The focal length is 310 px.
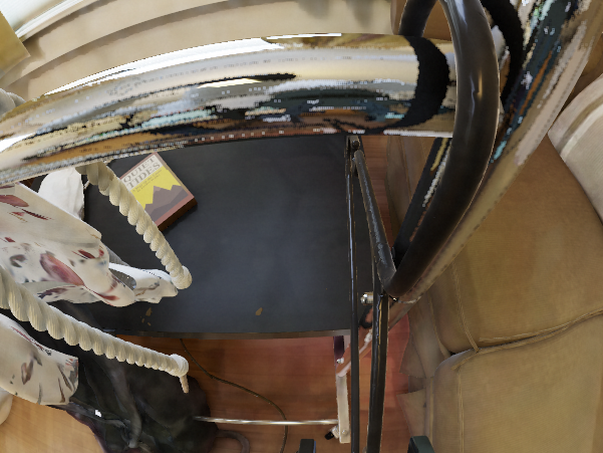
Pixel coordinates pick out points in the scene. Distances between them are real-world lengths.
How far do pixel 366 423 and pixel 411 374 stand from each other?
0.635 ft

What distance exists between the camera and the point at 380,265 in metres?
0.11

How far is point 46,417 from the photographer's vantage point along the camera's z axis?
27.95 inches

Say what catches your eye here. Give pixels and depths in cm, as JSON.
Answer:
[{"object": "black hanger", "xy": [469, 155], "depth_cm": 4.0}, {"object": "white rope", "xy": [102, 343], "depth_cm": 12.9}]

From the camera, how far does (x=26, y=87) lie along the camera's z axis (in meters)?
0.89

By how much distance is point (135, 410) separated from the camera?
18.27 inches

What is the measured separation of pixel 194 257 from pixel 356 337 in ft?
1.15

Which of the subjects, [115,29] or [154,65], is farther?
[115,29]

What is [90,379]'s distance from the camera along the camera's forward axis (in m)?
0.43

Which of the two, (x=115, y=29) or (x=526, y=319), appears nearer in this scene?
(x=526, y=319)

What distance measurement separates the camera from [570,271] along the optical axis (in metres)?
0.42

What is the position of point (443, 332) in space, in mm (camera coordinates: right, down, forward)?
(244, 183, 472)

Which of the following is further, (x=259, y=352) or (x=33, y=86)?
(x=33, y=86)

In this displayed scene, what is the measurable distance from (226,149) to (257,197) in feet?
0.50

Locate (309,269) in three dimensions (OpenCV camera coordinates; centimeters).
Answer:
(1.2, 6.6, 47.3)

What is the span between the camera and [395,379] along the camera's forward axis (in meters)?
0.77

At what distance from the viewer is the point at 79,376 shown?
16.74 inches

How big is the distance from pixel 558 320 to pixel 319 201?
0.47m
